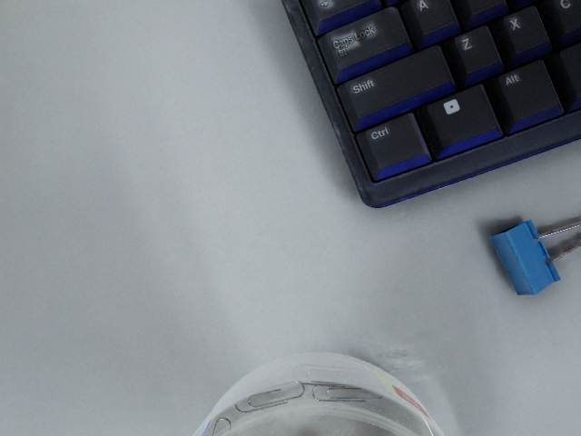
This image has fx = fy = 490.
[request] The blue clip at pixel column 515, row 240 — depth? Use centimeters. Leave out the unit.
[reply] 18.5
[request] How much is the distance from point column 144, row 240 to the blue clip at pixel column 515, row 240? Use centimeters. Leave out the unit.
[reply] 14.8
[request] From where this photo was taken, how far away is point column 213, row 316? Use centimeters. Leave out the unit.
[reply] 20.0
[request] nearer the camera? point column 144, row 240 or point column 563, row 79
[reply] point column 563, row 79
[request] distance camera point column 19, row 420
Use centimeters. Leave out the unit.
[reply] 20.1
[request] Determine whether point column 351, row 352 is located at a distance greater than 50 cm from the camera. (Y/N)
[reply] N
